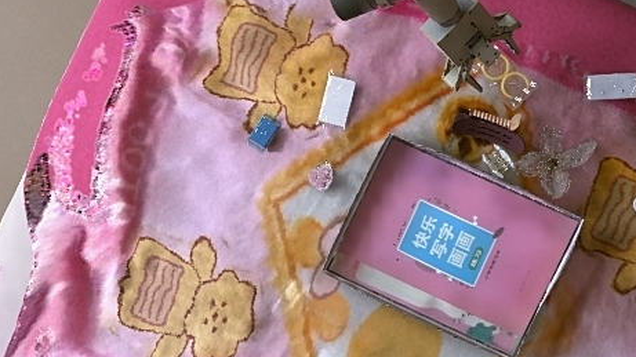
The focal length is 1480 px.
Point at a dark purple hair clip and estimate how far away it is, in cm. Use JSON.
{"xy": [515, 144], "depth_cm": 218.2}
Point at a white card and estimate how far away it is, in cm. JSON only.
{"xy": [333, 116], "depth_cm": 225.1}
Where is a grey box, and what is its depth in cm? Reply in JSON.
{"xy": [428, 150], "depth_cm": 222.7}
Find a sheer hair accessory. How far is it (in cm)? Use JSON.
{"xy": [553, 175], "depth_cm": 217.9}
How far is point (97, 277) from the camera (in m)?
2.32
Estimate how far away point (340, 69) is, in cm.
226.1
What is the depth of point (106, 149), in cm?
229.3
